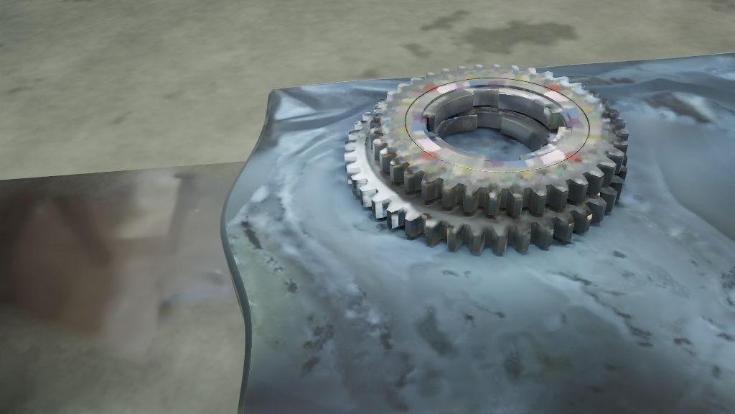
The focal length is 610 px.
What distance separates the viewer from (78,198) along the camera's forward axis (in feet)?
4.64

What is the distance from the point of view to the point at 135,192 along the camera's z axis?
1423 mm

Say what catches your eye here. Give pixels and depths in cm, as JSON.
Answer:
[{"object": "metal gear", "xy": [441, 173], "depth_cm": 20.8}]

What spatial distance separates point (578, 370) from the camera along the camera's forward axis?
167 millimetres

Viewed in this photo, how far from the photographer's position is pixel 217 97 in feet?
5.77

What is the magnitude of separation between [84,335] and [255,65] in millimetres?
1062

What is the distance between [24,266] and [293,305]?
1.25 m

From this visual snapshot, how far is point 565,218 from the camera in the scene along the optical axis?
20.1 cm

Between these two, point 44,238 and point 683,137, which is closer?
point 683,137

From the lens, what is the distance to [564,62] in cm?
182.0

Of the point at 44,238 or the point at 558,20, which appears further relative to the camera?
the point at 558,20

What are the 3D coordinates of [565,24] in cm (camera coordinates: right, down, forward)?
(65.5, -60.2, 202.6)

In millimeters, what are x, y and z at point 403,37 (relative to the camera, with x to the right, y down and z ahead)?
(119, -559, 2016)

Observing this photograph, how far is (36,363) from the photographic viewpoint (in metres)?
1.05

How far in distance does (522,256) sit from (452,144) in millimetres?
71

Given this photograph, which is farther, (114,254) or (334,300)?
(114,254)

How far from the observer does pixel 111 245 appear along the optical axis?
4.205 feet

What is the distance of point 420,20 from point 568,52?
0.52 m
